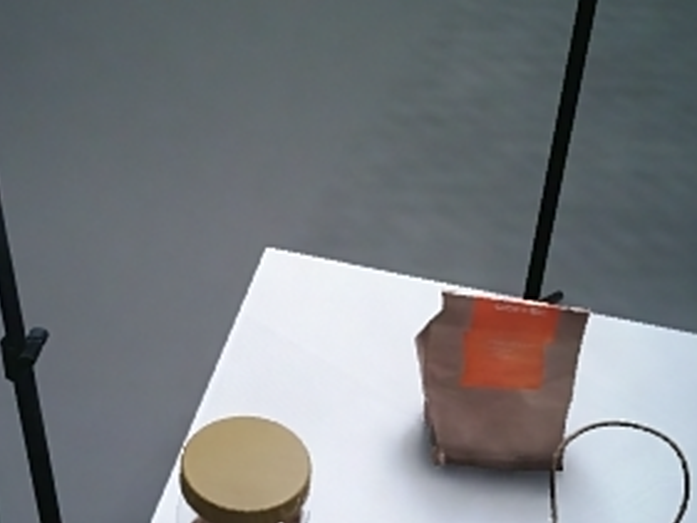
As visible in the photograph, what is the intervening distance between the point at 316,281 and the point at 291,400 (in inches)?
6.34

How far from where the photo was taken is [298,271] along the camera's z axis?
1581mm

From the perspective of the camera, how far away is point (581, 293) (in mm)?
2738

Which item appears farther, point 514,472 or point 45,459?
point 45,459

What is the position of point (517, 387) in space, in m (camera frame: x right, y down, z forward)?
(0.136, 0.102, 1.351)

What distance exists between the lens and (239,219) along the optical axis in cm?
282.1

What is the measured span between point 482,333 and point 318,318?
233 millimetres

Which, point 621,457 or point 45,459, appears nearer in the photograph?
point 621,457

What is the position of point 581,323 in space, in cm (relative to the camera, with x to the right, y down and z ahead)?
(18.5, 4.9, 132.9)

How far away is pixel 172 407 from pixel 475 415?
1.164 meters

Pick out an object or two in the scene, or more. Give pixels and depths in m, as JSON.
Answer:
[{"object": "brown package", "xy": [512, 382], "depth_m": 1.350}]

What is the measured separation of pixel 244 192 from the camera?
287.9 cm

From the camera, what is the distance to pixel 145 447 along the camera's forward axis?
2406mm

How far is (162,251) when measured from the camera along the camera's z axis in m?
2.742

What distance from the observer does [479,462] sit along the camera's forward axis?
140.3 cm

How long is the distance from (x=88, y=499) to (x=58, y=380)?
24.3 centimetres

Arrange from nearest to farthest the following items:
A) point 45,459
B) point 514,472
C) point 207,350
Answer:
point 514,472 → point 45,459 → point 207,350

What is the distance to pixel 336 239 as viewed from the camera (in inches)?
110.21
